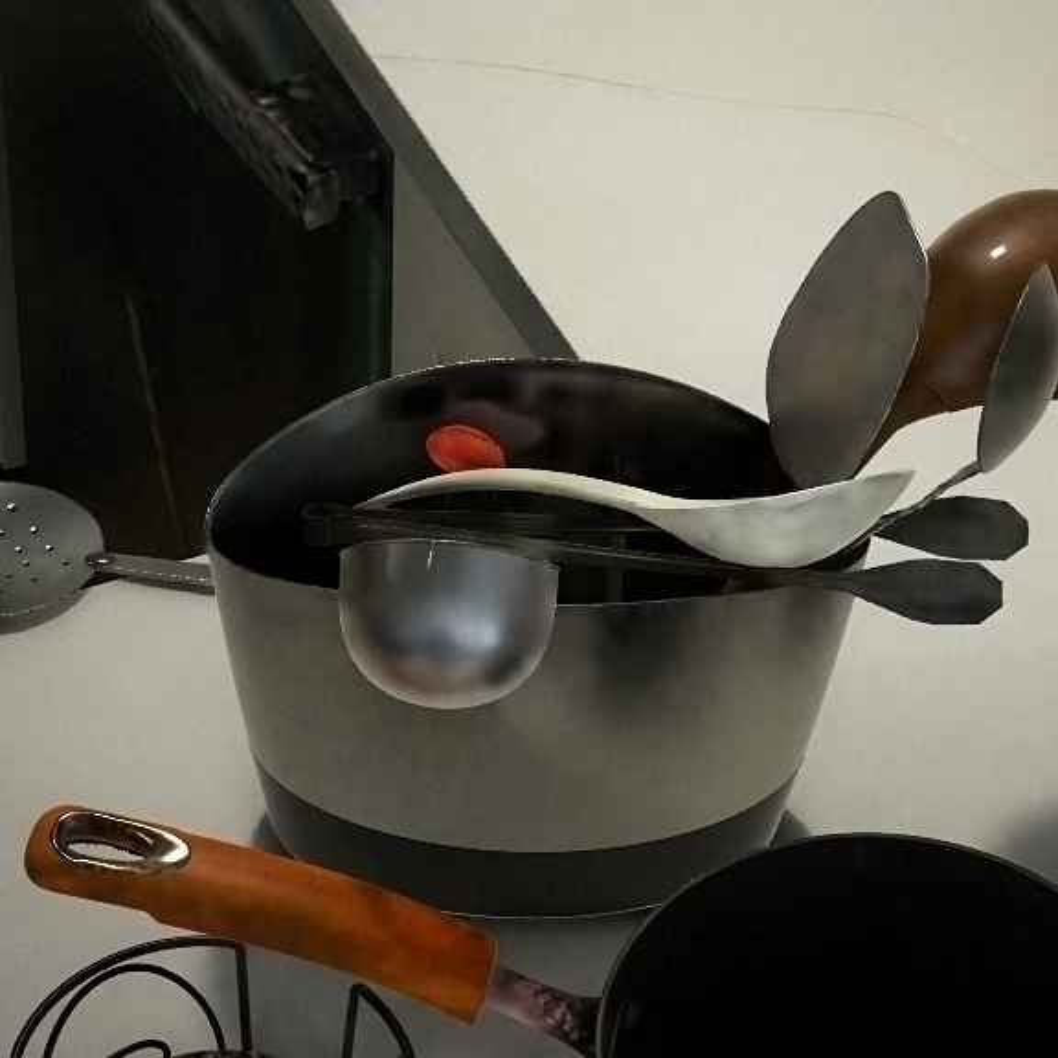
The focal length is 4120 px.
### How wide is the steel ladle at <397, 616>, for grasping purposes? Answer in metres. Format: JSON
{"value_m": 0.06}

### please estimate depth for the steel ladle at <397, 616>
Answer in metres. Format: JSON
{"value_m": 1.17}

